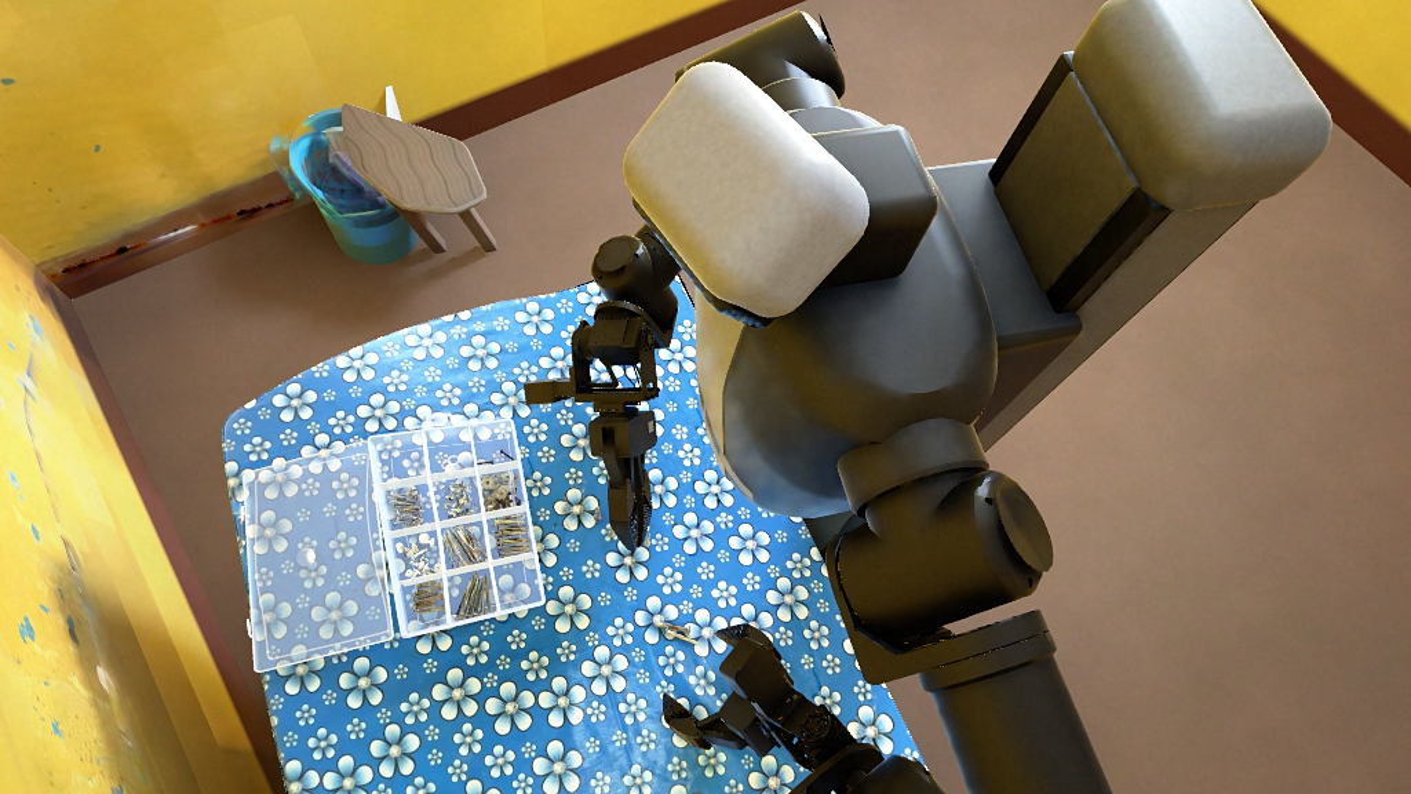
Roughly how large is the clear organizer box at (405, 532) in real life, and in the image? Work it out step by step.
Real size ≈ 36.6 cm
Opposite edges: (248, 570), (528, 504)
Size in the image = √((528 - 248)² + (570 - 504)²) = 288 px
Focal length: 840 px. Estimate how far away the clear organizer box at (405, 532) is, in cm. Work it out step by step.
Distance from the camera = focal length × real size / size in the image = 840 × 36.6 / 288 = 106.8 cm
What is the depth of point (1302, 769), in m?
1.834
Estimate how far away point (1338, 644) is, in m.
1.970
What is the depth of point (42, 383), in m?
1.517
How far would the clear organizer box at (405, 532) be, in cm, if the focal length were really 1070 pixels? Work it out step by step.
Distance from the camera = focal length × real size / size in the image = 1070 × 36.6 / 288 = 136.0 cm
